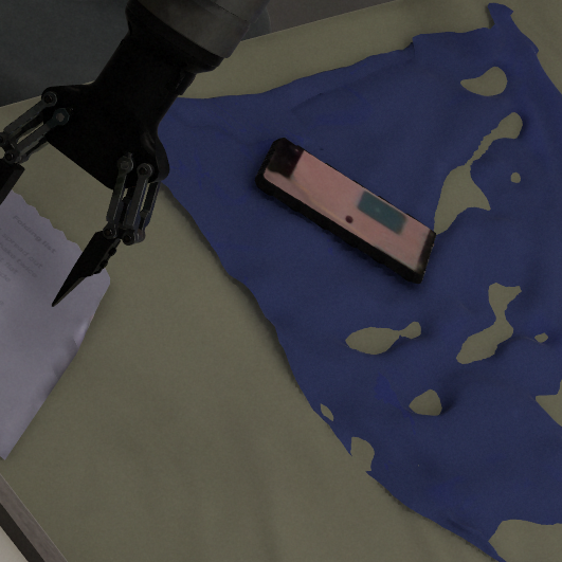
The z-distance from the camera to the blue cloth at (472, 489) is 1.31 m.
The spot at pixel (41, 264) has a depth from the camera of 1.23 m.
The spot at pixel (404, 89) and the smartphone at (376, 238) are 0.25 m apart.
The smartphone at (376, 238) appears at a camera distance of 1.44 m.
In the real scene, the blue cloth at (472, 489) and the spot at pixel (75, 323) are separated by 0.33 m, point to point.
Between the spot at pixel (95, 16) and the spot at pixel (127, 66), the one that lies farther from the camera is the spot at pixel (95, 16).
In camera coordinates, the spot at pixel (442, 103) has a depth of 1.67 m.
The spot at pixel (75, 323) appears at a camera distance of 1.21 m.
